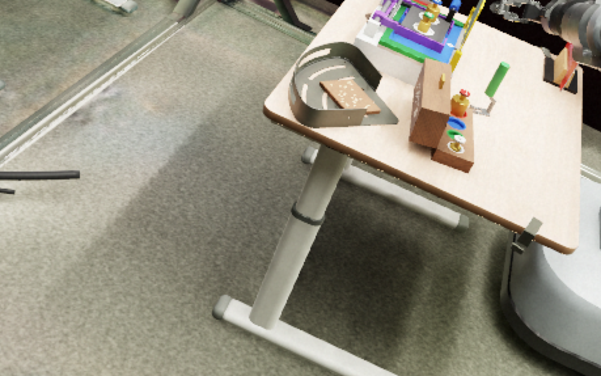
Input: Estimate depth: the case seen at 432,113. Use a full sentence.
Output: The depth of the case seen at 432,113 is 130 cm.
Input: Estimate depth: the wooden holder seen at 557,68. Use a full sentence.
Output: The depth of the wooden holder seen at 557,68 is 180 cm.
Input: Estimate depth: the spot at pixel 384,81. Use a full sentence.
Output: The depth of the spot at pixel 384,81 is 153 cm.
